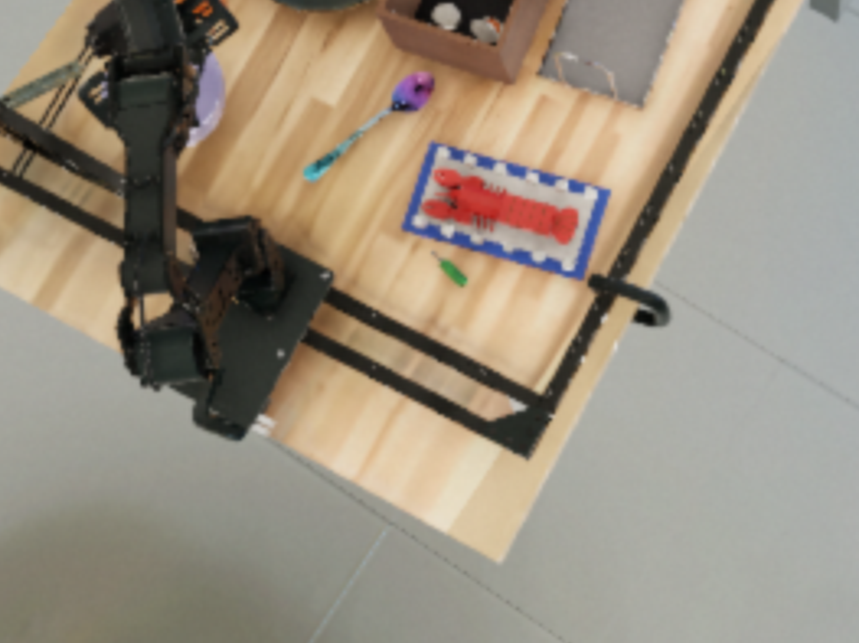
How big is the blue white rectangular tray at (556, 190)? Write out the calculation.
Real span: about 23.3 cm
Edges: (415, 184), (597, 236)
Span in pixels = sqrt((597 - 415)^2 + (236 - 184)^2) = 189 px
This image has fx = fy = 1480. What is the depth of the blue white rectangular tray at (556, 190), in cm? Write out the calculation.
Distance = focal length * real span / span in pixels = 1480 * 23.3 / 189 = 182.5 cm
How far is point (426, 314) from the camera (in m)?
1.779
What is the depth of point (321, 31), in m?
1.865
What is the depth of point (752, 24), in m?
1.788
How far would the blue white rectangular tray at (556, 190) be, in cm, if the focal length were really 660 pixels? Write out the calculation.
Distance = focal length * real span / span in pixels = 660 * 23.3 / 189 = 81.4 cm
